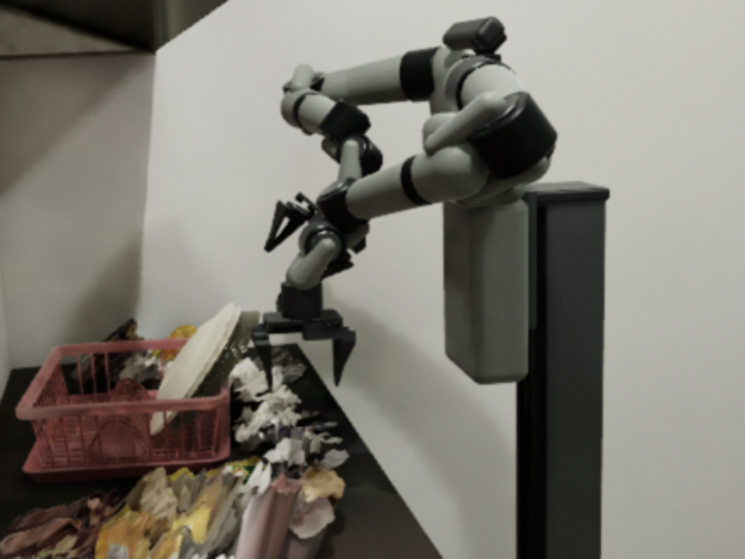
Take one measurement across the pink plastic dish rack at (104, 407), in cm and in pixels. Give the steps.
Real size: about 30.8 cm
Opposite edges: (15, 410), (228, 395)
Size in pixels = sqrt((228 - 15)^2 + (410 - 395)^2) = 214 px
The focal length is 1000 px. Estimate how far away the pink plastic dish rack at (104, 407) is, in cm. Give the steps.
Depth = focal length * real size / size in pixels = 1000 * 30.8 / 214 = 143.9 cm
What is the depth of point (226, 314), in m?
1.597
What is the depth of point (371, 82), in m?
1.709
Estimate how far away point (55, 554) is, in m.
1.171
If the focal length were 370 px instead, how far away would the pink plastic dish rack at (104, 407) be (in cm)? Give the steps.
Depth = focal length * real size / size in pixels = 370 * 30.8 / 214 = 53.3 cm
